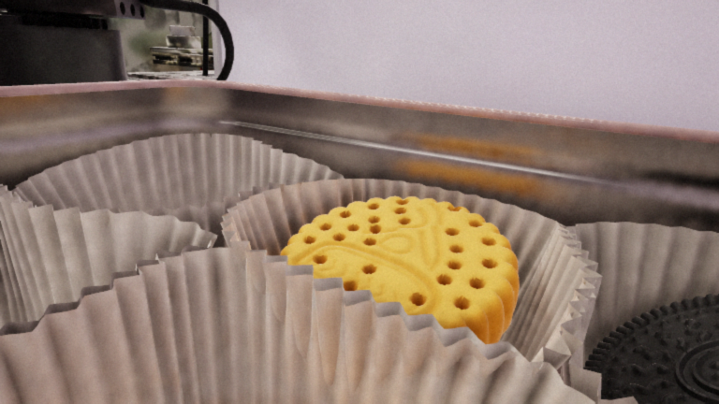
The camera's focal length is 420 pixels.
- the point at (200, 286) depth estimate: 0.071 metres
- the point at (699, 395) depth estimate: 0.063 metres
- the point at (72, 64) depth estimate: 0.205 metres
- the point at (247, 238) depth estimate: 0.090 metres
- the point at (91, 41) depth estimate: 0.209 metres
- the point at (312, 339) depth estimate: 0.065 metres
